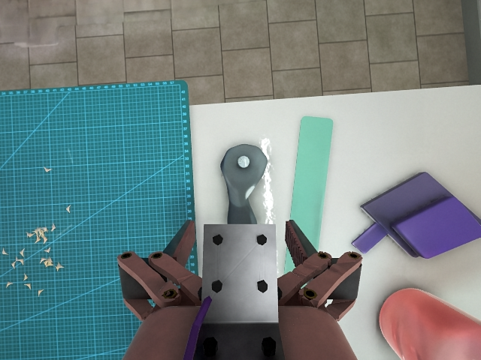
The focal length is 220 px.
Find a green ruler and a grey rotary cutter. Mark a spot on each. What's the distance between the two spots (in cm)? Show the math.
Green ruler: at (315, 139), depth ≈ 29.8 cm
Grey rotary cutter: at (251, 159), depth ≈ 28.3 cm
Difference across the image ≈ 9.2 cm
Depth difference = 29.8 - 28.3 = 1.5 cm
Distance = √(difference across the image² + depth difference²) = √(9.2² + 1.5²) = 9.3 cm
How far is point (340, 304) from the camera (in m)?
0.132
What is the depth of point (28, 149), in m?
0.301
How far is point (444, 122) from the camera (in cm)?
30.0
